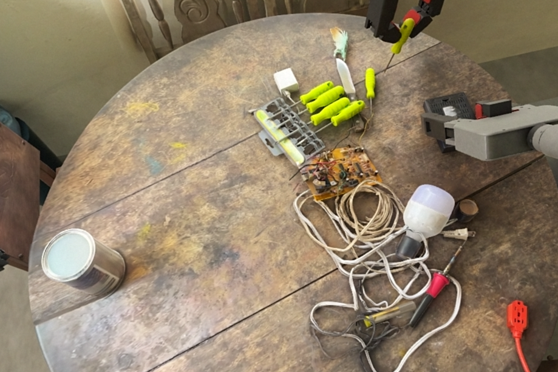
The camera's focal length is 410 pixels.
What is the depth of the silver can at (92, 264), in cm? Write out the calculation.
Physical span: about 16.0 cm
Edge pixels: (46, 246), (123, 277)
Span in pixels = sqrt((123 - 46)^2 + (277 - 246)^2) = 83 px
Distance = focal length * physical span / span in pixels = 410 * 16.0 / 83 = 79.0 cm
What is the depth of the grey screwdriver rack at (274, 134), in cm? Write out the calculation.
Physical span: about 10.4 cm
Edge pixels: (269, 149), (300, 119)
Span in pixels = sqrt((300 - 269)^2 + (149 - 119)^2) = 43 px
Distance = focal length * physical span / span in pixels = 410 * 10.4 / 43 = 99.2 cm
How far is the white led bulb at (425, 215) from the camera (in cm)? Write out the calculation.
Physical span: about 9.4 cm
Edge pixels: (416, 231), (441, 189)
Span in pixels = sqrt((441 - 416)^2 + (231 - 189)^2) = 49 px
Distance = focal length * physical span / span in pixels = 410 * 9.4 / 49 = 78.7 cm
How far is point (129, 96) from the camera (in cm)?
110.2
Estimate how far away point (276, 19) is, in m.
1.17
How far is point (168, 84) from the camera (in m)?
1.11
